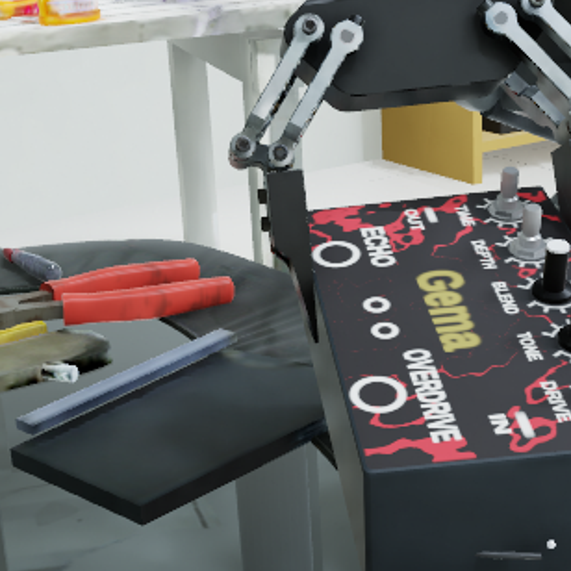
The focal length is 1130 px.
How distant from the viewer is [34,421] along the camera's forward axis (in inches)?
18.62

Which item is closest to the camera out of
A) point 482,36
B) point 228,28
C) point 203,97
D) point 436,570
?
point 436,570

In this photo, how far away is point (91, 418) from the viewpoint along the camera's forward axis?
49.9 cm

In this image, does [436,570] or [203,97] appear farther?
[203,97]

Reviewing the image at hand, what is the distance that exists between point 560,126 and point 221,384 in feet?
0.656

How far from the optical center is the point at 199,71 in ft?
4.468

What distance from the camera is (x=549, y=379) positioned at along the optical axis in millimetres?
342

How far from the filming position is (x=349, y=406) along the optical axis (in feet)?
1.099

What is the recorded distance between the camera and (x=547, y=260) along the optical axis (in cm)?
36.8

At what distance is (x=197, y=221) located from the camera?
1416 millimetres

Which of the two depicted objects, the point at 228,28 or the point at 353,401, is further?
the point at 228,28

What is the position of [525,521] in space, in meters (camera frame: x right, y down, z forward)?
(0.067, 0.067, 0.327)

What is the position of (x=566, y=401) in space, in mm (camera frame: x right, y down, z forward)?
(80, 33, 334)

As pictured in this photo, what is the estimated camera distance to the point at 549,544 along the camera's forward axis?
32.6 cm

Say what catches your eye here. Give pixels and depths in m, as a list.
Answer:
- red-handled pliers [119,301]: 0.621 m
- black rectangular cover [177,425]: 0.488 m

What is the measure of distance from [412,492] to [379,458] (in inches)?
0.51

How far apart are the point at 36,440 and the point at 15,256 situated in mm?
295

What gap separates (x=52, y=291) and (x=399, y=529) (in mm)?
356
